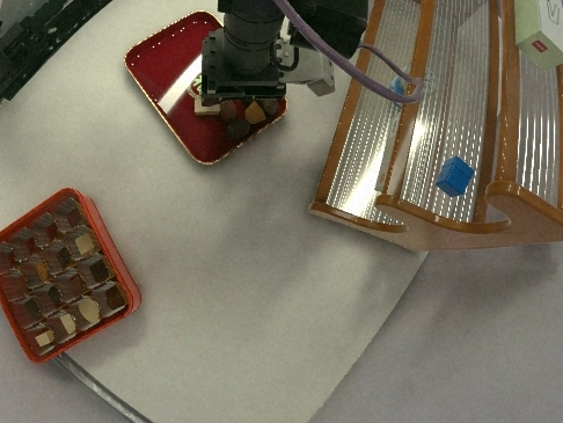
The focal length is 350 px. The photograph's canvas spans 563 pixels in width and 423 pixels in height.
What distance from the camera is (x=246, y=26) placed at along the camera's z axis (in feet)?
0.921

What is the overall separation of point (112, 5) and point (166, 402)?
65.9cm

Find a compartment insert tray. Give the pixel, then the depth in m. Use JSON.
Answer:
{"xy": [11, 262], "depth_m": 0.417}

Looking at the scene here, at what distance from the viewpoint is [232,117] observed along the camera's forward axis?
491mm

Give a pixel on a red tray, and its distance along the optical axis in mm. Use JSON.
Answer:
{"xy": [158, 71], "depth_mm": 498}

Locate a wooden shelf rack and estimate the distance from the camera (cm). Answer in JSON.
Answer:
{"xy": [429, 128], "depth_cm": 39.1}

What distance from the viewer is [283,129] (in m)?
0.524

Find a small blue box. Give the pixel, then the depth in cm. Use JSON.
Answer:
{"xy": [453, 183], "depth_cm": 35.9}

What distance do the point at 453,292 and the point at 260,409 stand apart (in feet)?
1.040

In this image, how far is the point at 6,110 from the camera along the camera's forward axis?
446 mm

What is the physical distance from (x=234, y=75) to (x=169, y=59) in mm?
211

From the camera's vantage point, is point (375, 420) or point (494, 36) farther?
point (494, 36)

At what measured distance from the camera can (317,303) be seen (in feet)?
1.627

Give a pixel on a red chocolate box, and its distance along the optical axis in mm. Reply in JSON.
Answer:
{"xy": [101, 233], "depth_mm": 420}

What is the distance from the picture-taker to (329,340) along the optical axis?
491 millimetres

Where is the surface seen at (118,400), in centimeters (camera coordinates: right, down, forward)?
(-24.4, 28.4, 43.7)

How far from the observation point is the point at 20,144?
446mm

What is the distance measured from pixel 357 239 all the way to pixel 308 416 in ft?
0.925

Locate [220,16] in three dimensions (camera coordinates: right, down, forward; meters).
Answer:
(-0.105, -0.333, 0.534)

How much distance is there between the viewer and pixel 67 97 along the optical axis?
1.541 ft

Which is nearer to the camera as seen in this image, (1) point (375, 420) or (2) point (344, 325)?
(1) point (375, 420)
